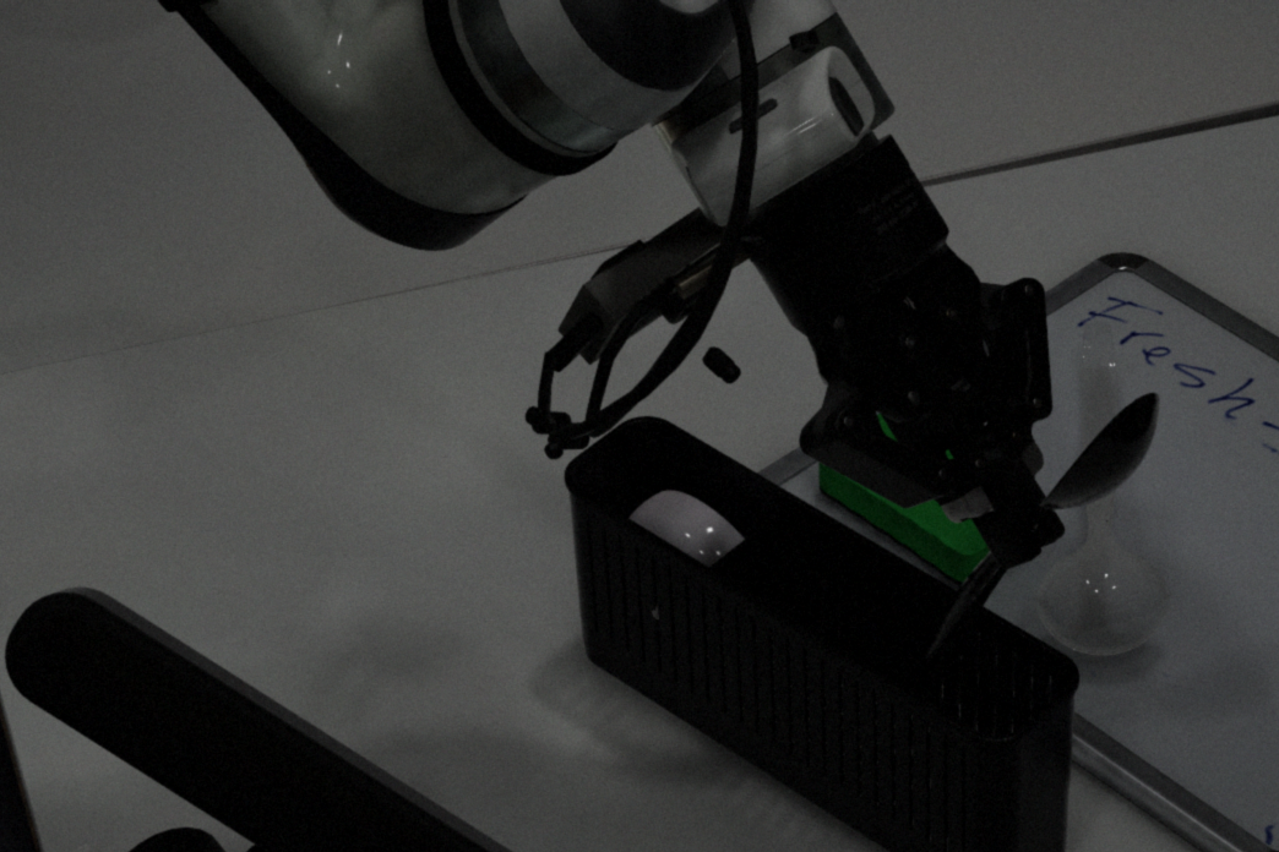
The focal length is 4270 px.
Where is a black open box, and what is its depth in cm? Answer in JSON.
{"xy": [931, 797], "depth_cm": 185.5}
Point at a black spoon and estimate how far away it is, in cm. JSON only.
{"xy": [1132, 442], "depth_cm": 166.1}
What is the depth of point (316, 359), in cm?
216.4
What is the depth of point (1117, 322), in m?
2.155
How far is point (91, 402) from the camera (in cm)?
214.3
